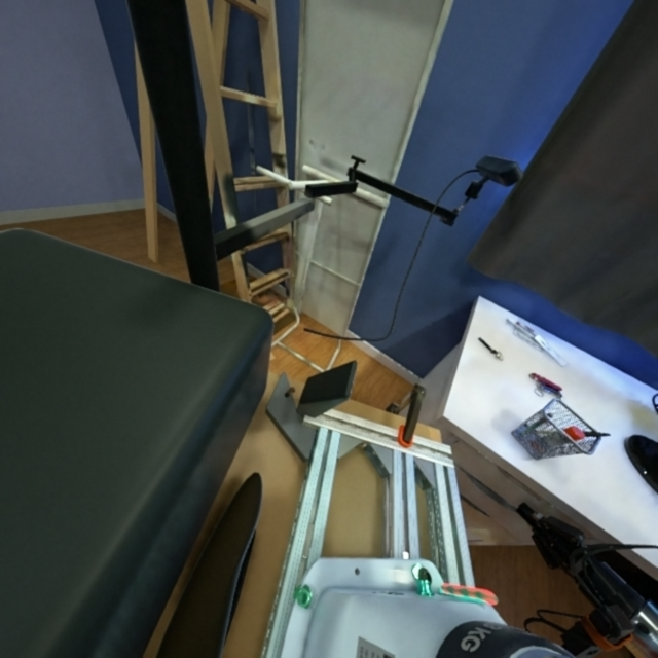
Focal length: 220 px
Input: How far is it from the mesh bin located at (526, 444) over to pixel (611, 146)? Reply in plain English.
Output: Just about 812 mm.
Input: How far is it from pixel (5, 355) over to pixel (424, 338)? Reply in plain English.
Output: Just about 1406 mm.
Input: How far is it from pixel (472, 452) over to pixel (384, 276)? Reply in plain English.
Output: Just about 926 mm.
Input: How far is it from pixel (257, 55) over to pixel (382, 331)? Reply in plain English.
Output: Just about 1534 mm.
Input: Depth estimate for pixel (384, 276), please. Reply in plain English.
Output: Around 1264 mm.
